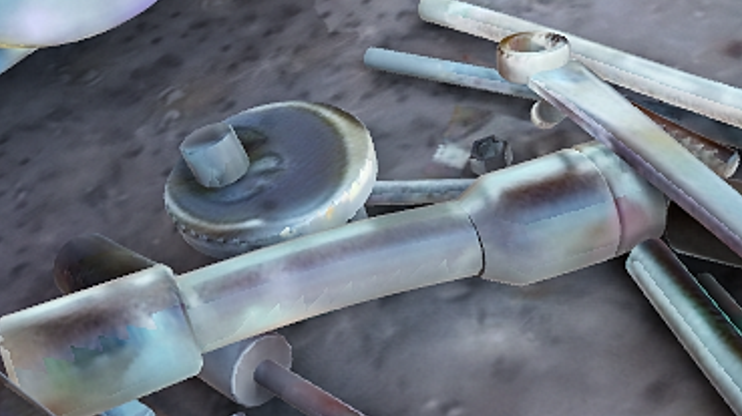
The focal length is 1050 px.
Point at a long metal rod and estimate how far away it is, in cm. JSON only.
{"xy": [248, 374], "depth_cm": 24.9}
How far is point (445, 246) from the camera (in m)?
0.248
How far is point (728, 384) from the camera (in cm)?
23.0
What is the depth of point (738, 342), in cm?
23.4
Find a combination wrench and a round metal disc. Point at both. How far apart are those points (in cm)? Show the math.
Combination wrench: at (738, 222), depth ≈ 23.8 cm
Round metal disc: at (304, 149), depth ≈ 26.7 cm
Gap across the image ≈ 10.4 cm
Depth gap = 26.7 - 23.8 = 2.9 cm
Distance = √(gap across the image² + depth gap²) = √(10.4² + 2.9²) = 10.8 cm
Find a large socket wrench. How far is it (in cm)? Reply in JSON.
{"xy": [99, 346], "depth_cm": 22.3}
